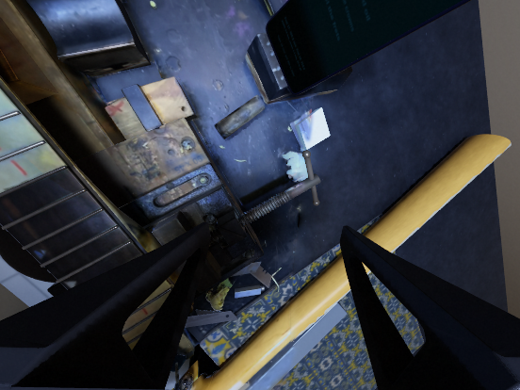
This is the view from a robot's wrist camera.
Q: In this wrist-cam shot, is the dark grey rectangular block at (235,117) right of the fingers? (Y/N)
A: N.
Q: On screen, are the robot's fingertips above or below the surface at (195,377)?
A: In the image, the robot's fingertips are above the surface at (195,377).
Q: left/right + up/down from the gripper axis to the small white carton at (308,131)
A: To center the small white carton at (308,131) on the tool axis, the gripper moves 4.5 centimetres right and 2.3 centimetres up.
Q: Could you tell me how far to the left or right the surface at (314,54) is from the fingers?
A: My estimate is 3.5 centimetres right.
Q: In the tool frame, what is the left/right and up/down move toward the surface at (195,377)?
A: 13.2 centimetres left and 34.5 centimetres down in the tool frame.
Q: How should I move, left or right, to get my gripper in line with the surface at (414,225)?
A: Right, as far as I can tell.
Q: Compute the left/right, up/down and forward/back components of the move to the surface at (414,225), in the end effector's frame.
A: The TCP reaches the surface at (414,225) after a tool-frame translation of 22.7 centimetres right, 12.5 centimetres down and 15.0 centimetres forward.
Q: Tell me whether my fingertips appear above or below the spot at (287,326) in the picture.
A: The fingertips appear above the spot at (287,326) in the picture.
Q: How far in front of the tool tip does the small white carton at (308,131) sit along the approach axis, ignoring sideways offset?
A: Estimated 17.7 centimetres.
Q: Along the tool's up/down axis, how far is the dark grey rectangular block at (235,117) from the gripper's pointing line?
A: 4.8 centimetres up in the wrist view.
